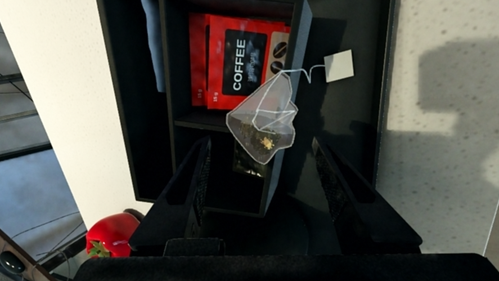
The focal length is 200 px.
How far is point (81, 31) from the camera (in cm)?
26.2
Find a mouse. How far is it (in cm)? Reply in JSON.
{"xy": [12, 260], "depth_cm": 76.0}
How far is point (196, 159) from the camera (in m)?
0.11
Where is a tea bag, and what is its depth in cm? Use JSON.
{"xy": [249, 126], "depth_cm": 12.1}
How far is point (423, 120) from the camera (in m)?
0.17
